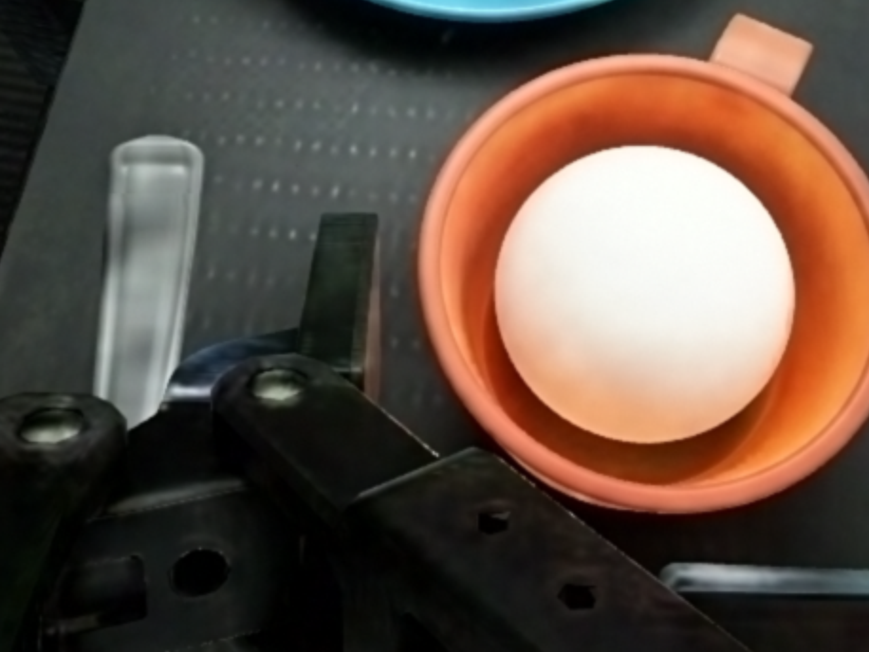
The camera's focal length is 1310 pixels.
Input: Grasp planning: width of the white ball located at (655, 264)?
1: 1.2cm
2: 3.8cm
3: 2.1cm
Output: 2
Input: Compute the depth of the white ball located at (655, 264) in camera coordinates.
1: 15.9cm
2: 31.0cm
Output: 1
